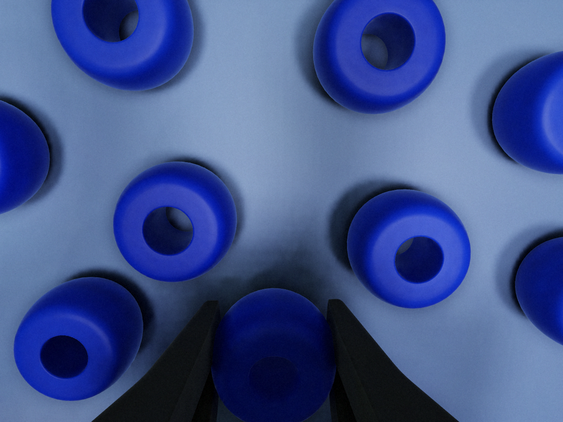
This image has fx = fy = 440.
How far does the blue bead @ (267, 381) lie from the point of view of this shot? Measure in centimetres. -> 9.9 cm
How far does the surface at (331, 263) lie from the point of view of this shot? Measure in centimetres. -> 12.1 cm
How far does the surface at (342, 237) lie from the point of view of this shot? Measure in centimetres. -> 11.9 cm
